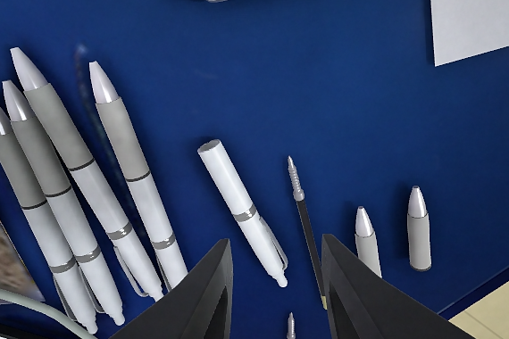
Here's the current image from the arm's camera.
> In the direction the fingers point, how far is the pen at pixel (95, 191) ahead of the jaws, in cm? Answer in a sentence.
To be level with the pen at pixel (95, 191), the gripper must still advance 5.1 centimetres.
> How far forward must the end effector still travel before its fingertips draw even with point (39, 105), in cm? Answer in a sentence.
The fingertips would draw even with point (39, 105) after a forward move of 5.1 centimetres.
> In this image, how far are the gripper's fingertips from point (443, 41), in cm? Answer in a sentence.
Right now, point (443, 41) is 11.0 centimetres from the gripper tips.
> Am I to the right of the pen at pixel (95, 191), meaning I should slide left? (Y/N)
Y
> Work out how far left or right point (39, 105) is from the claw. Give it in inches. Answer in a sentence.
In the left-right direction, point (39, 105) is displaced from the claw by 3.7 inches to the left.
